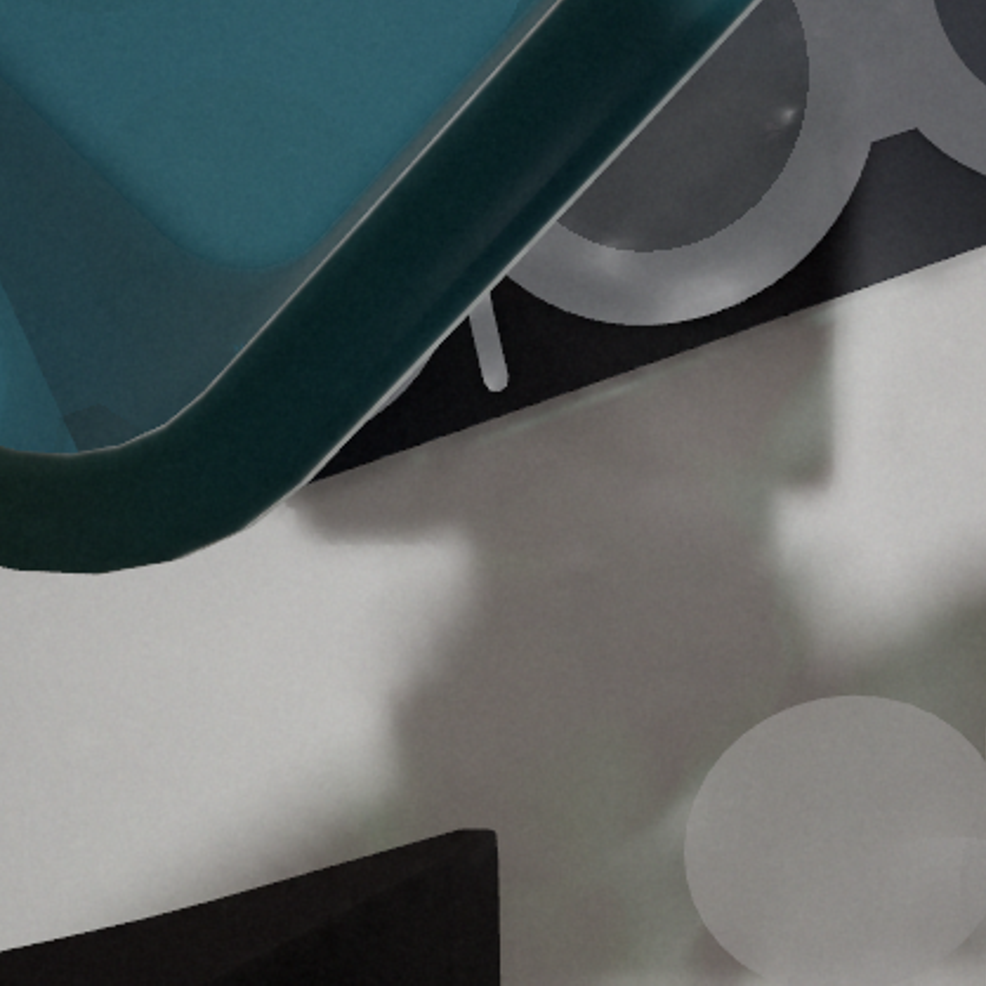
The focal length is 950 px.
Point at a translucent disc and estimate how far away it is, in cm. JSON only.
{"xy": [756, 836], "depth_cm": 18.2}
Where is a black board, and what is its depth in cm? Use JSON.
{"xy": [902, 189], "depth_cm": 16.0}
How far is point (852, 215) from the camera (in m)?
0.161
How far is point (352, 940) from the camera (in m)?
0.033
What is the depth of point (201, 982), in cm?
2.3
